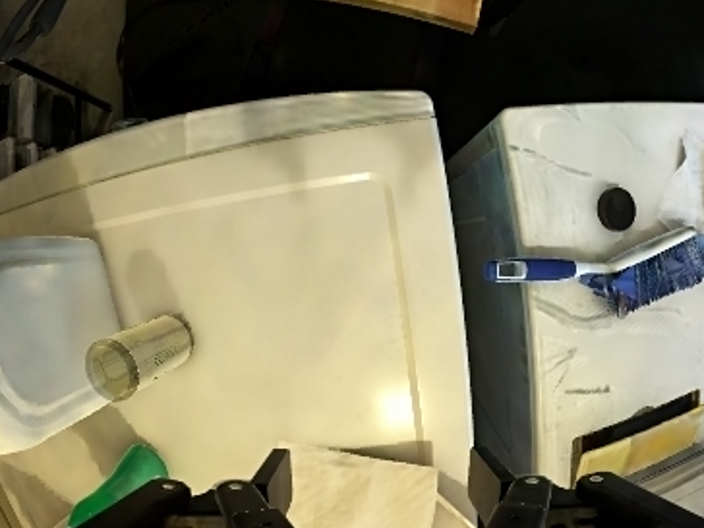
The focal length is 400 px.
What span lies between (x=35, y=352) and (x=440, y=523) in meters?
0.39

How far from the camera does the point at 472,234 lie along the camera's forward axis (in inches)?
25.00

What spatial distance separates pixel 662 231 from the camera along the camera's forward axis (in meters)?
0.39

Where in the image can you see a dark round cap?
(623,209)

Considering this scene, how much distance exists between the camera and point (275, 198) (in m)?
0.33

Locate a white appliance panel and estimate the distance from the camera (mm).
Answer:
(244, 128), 328 mm

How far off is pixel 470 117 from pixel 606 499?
1401 millimetres

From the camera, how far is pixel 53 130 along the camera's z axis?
107.2 centimetres

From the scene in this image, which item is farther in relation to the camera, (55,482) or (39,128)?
(39,128)

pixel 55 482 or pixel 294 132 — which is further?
pixel 55 482

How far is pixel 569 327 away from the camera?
1.324ft

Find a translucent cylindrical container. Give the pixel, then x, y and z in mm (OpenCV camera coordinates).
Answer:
(155, 341), at (-152, 60, 282)

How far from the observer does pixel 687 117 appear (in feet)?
1.23

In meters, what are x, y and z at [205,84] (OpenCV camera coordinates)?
(-0.560, -0.677, 1.349)

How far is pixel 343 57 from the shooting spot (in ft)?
4.31

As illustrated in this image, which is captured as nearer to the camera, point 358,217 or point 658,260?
point 358,217

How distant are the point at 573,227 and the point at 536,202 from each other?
53 millimetres

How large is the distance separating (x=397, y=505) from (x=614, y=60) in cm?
173.3

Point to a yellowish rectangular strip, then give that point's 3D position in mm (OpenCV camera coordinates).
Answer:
[637,445], at (363, 238, 386)

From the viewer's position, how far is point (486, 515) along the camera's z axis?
109 mm

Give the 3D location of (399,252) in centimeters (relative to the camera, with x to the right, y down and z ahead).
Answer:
(3.9, -1.0, 32.8)
